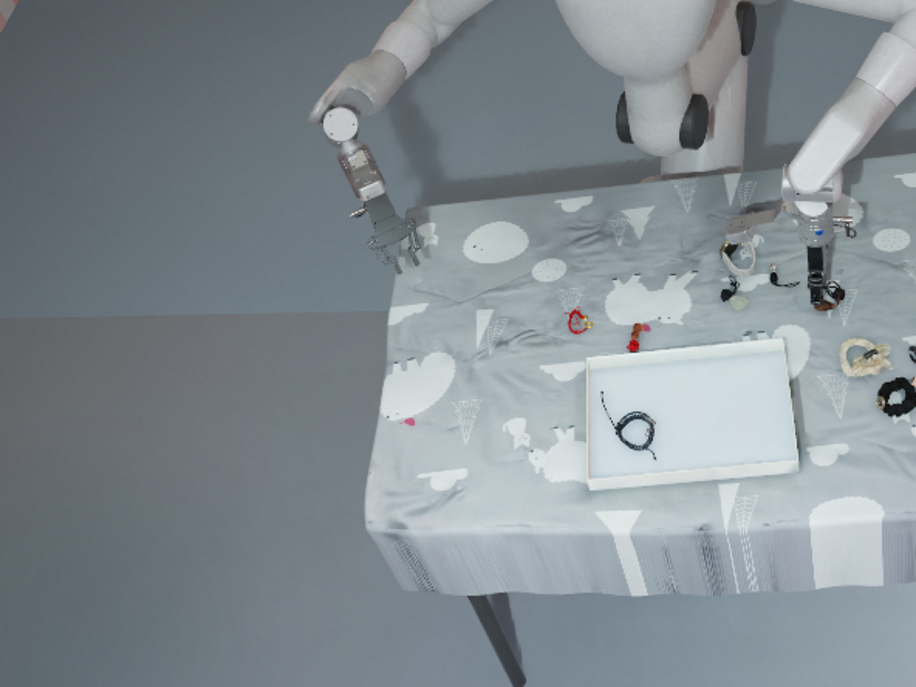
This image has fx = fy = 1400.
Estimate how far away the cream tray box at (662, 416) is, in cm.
228.6
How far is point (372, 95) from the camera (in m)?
2.43
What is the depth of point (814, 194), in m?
2.13
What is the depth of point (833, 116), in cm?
210.0
